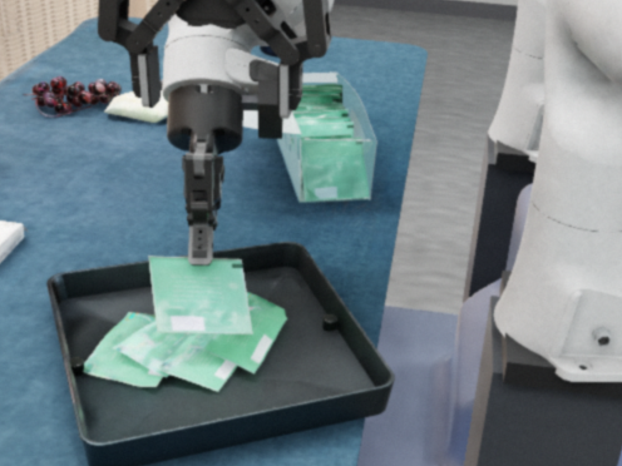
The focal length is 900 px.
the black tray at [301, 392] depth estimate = 0.831 meters
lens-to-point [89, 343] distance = 0.882 meters
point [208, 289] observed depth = 0.857 meters
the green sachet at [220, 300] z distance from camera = 0.856 meters
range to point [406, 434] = 1.283 meters
